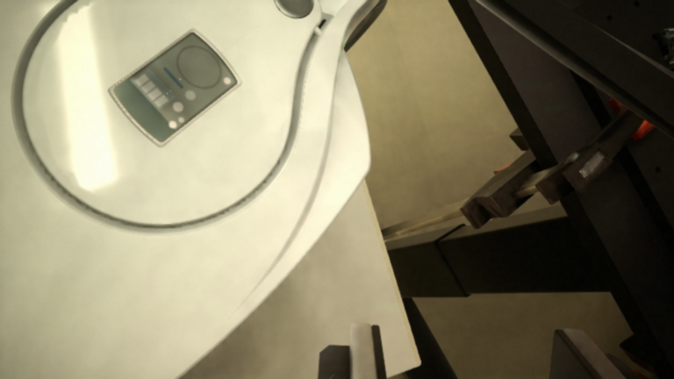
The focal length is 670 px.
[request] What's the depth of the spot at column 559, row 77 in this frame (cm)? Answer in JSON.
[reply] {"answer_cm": 43.8}
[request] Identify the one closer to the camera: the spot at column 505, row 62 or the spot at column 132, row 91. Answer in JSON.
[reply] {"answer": "spot at column 132, row 91"}
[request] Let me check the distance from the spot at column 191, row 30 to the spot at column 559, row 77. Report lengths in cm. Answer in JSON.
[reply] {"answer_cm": 29.6}
